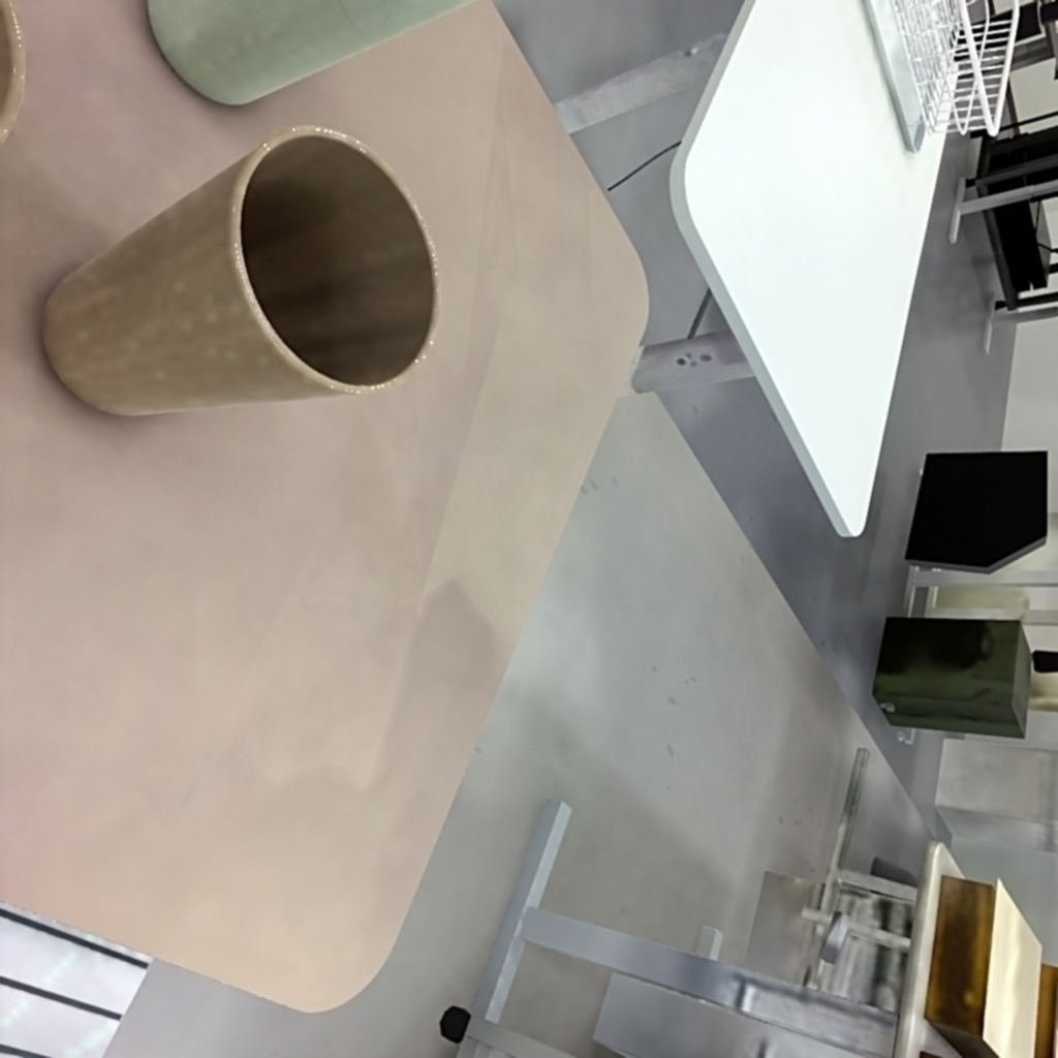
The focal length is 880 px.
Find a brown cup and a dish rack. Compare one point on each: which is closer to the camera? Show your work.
Brown cup: at (196, 308), depth ~ 28.4 cm
Dish rack: at (910, 68), depth ~ 134.7 cm
Comparison: 28.4 < 134.7
Answer: brown cup
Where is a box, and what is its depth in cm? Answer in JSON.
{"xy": [984, 986], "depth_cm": 132.9}
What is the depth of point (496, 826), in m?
1.922
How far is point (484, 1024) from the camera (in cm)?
170.5
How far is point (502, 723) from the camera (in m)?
1.950
